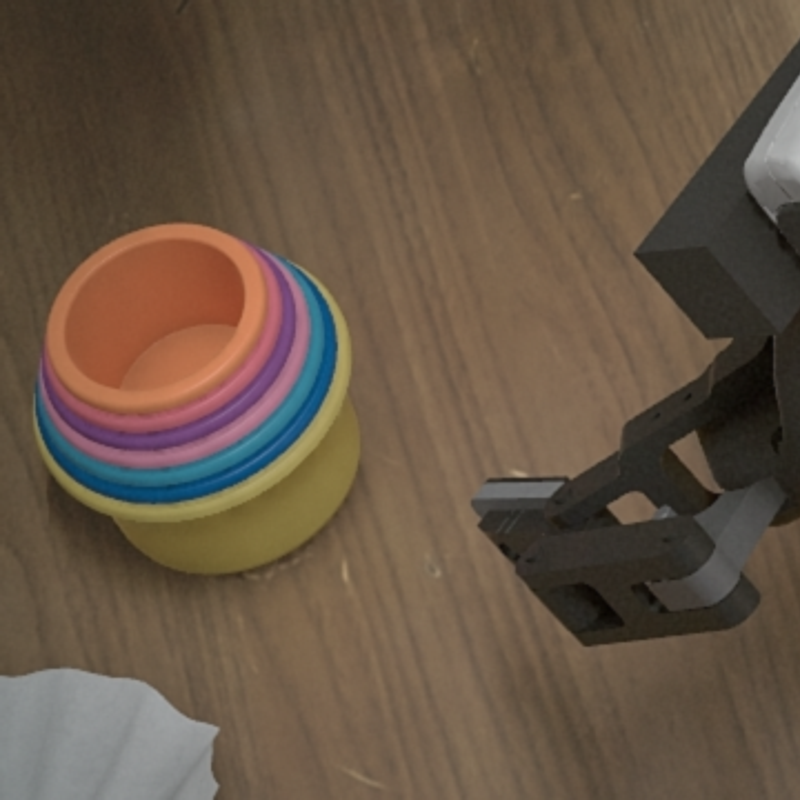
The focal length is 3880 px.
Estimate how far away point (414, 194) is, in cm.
110.6
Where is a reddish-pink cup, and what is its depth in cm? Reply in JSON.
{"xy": [256, 363], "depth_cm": 99.3}
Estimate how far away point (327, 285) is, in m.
1.093
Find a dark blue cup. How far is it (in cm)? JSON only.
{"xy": [330, 327], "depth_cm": 101.9}
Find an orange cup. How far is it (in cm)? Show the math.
Pixel: (114, 310)
Edges: (53, 370), (259, 267)
Apparent size = sqrt((259 - 53)**2 + (370 - 267)**2) = 230 px
Real size ~ 5.9 cm
Distance = focal length * real size / apparent size = 3880 * 5.9 / 230 = 99.5 cm
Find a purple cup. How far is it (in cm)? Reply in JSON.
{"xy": [290, 314], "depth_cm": 100.5}
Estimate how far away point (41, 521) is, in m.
1.066
